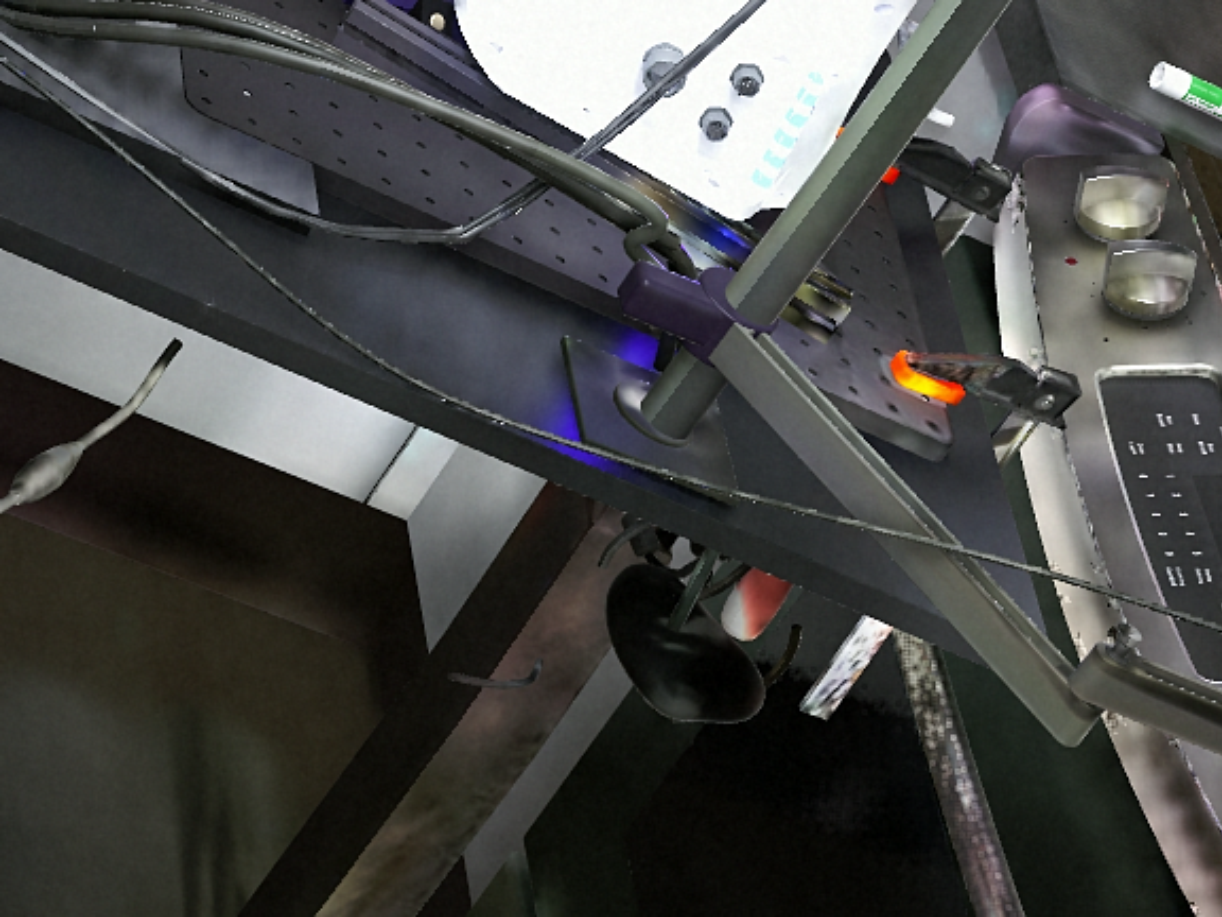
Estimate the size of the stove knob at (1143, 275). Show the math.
Actual span: about 5.4 cm
Endpoints: (1103, 269), (1191, 284)
Apparent span = sqrt((1191 - 1103)^2 + (284 - 269)^2) = 89 px
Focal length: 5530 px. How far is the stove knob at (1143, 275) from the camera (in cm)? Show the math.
Depth = focal length * actual span / apparent span = 5530 * 5.4 / 89 = 335.5 cm
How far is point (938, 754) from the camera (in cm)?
303.6
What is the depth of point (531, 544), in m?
3.100
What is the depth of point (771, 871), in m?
3.312
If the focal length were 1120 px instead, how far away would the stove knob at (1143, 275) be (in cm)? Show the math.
Depth = focal length * actual span / apparent span = 1120 * 5.4 / 89 = 68.0 cm
